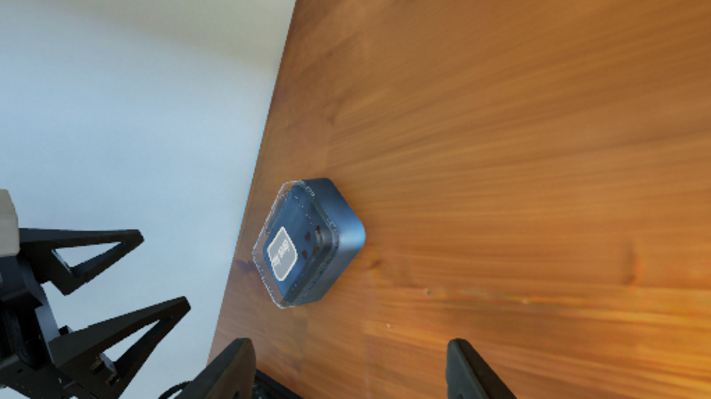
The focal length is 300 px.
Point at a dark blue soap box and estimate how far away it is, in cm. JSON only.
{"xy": [290, 239], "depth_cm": 27.8}
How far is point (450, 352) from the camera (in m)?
0.096
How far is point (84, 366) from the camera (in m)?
0.183
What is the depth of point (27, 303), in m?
0.204
